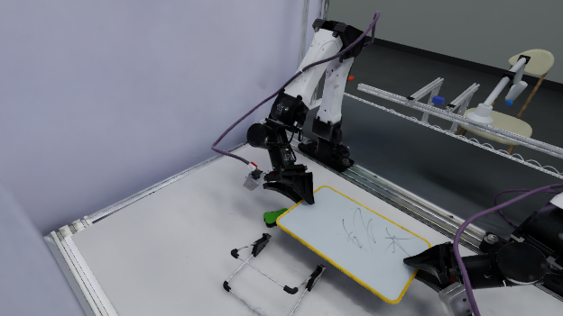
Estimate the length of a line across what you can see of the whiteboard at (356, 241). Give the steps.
Actual span ~ 30.1 cm
Endpoints: (295, 204), (414, 276)
Apparent span = sqrt((414 - 295)**2 + (276 - 204)**2) = 139 px
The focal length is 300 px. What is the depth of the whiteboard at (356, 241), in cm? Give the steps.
Distance from the camera = focal length * actual span / apparent span = 300 * 30.1 / 139 = 65.0 cm
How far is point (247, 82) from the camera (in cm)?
104.2
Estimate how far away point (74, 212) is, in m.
0.819
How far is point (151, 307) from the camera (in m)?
0.607
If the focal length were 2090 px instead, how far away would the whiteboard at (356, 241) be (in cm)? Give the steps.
Distance from the camera = focal length * actual span / apparent span = 2090 * 30.1 / 139 = 452.6 cm
